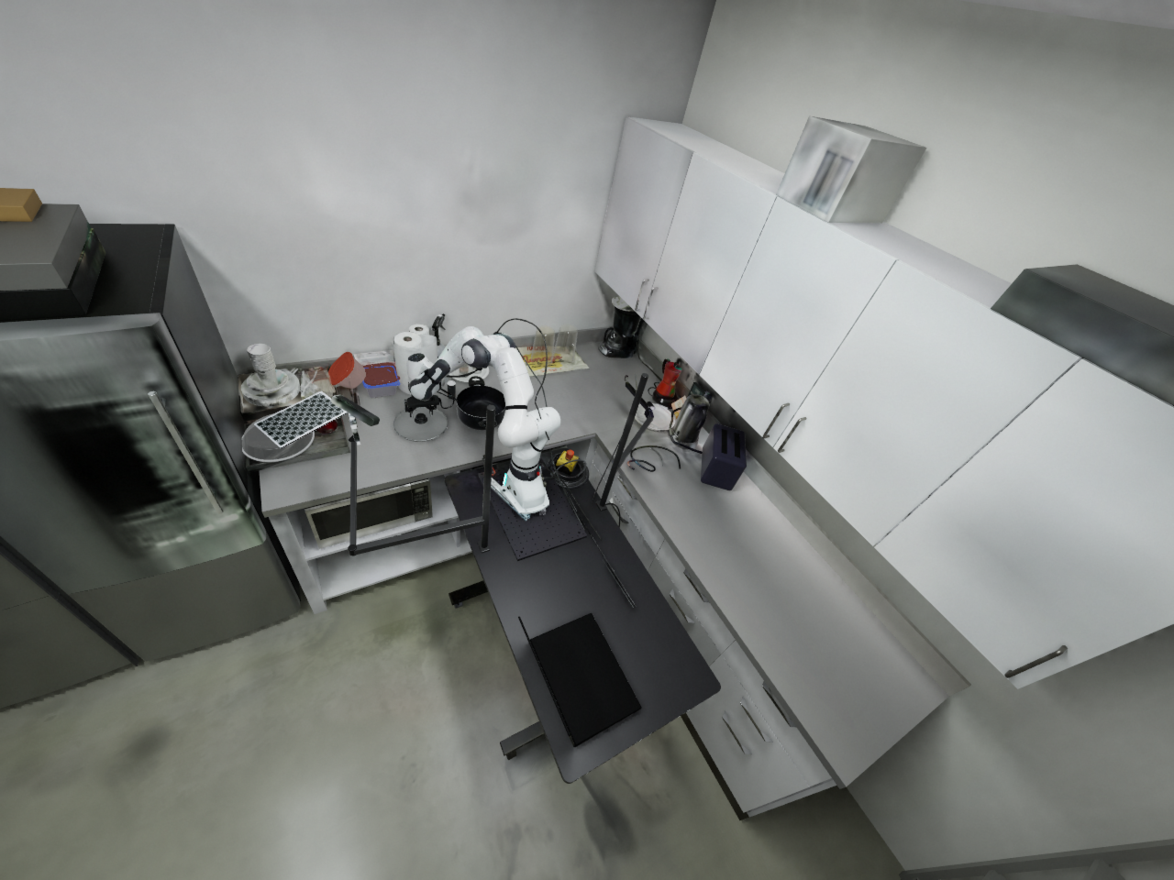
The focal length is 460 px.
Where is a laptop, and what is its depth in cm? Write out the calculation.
Pixel: (589, 677)
Endpoints: (545, 682), (611, 649)
Size in the image = √((611 − 545)² + (682 − 649)²) = 74 px
Physical size ≈ 24.3 cm
Depth = focal length × physical size / size in the image = 460 × 24.3 / 74 = 151.1 cm
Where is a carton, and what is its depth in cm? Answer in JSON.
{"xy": [24, 247], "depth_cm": 116.1}
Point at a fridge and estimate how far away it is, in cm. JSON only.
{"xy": [137, 414], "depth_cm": 135.8}
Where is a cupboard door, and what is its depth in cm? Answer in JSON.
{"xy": [655, 177], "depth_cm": 208.5}
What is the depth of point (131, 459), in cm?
143.3
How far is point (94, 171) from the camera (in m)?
1.508
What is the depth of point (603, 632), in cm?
163.1
